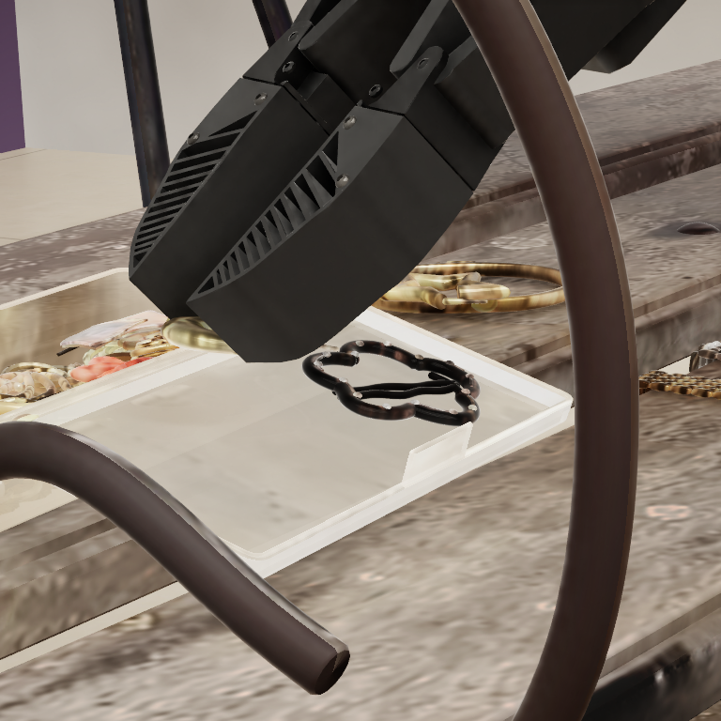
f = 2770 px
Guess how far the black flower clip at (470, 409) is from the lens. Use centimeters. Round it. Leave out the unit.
69
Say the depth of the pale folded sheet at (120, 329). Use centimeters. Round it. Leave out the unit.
73
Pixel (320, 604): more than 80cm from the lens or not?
nope
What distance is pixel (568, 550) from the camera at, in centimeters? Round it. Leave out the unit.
40
